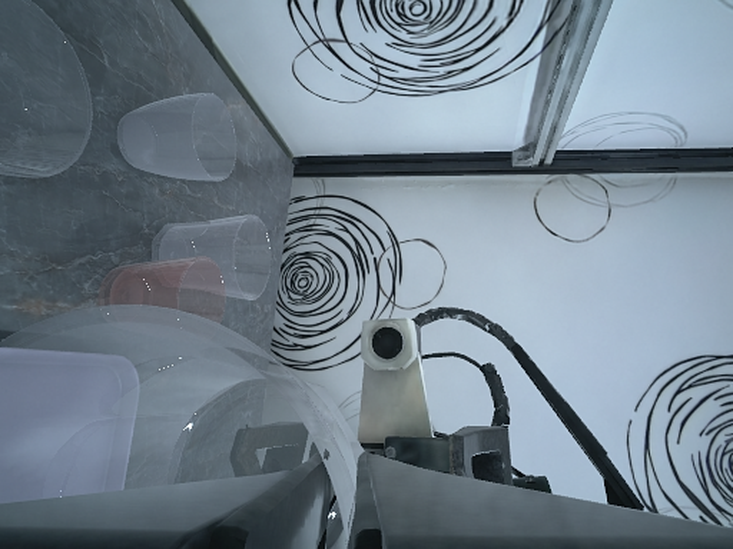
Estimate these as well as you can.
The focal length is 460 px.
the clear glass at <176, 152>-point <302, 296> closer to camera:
the clear glass at <176, 152>
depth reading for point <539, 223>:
75 centimeters
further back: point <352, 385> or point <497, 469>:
point <352, 385>
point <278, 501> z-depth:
3 centimeters
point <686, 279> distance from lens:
69 centimeters
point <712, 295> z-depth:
67 centimeters
